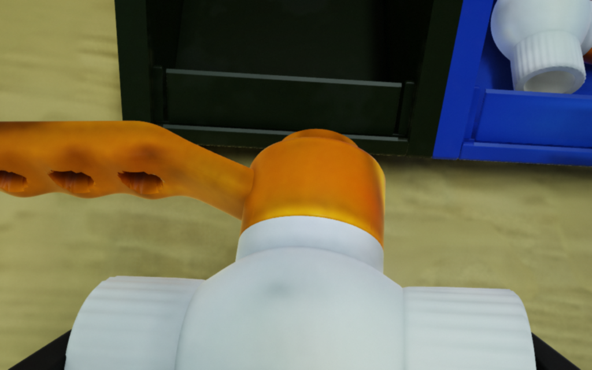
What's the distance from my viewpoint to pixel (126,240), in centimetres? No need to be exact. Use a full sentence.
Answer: From the viewpoint of this photo, pixel (126,240) is 24 centimetres away.
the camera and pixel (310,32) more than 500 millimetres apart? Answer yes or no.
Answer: No.
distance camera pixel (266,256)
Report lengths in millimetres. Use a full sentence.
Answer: Pixel (266,256) lies at roughly 94 millimetres from the camera.
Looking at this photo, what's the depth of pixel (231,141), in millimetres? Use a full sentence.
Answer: From the viewpoint of this photo, pixel (231,141) is 232 millimetres away.
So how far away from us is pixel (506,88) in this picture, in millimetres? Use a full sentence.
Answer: The camera sees pixel (506,88) at a depth of 282 millimetres.
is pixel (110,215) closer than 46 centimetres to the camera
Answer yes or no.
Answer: Yes.
